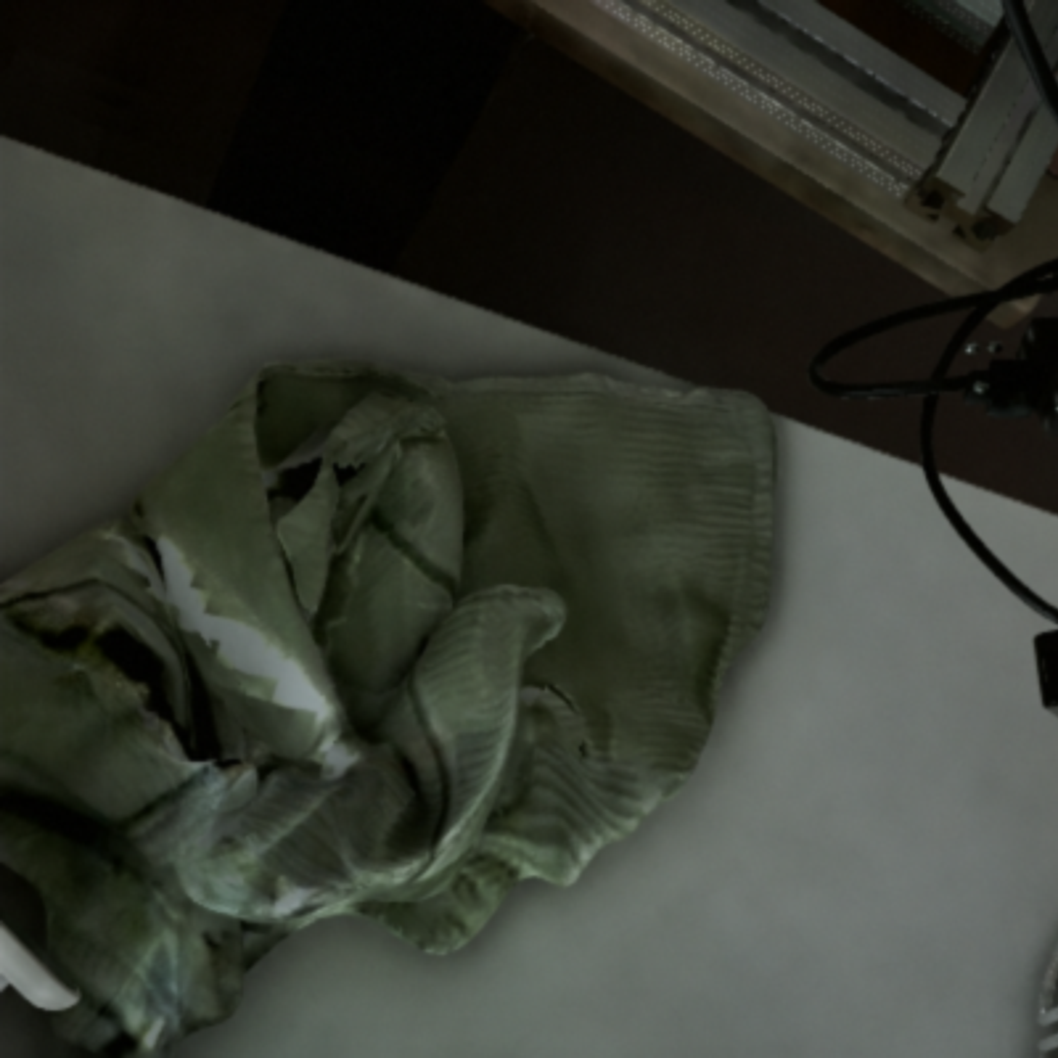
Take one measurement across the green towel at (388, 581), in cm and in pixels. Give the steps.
Physical span: about 22.0 cm
Endpoints: (388, 365), (388, 930)
Span in pixels = 930 - 365 = 565 px
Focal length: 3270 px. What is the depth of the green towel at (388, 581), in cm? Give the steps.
Distance = focal length * physical span / span in pixels = 3270 * 22.0 / 565 = 127.3 cm
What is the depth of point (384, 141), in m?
1.523
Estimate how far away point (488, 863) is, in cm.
119.6
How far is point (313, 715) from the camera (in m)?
1.177
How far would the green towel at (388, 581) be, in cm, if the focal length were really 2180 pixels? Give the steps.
Distance = focal length * physical span / span in pixels = 2180 * 22.0 / 565 = 84.9 cm
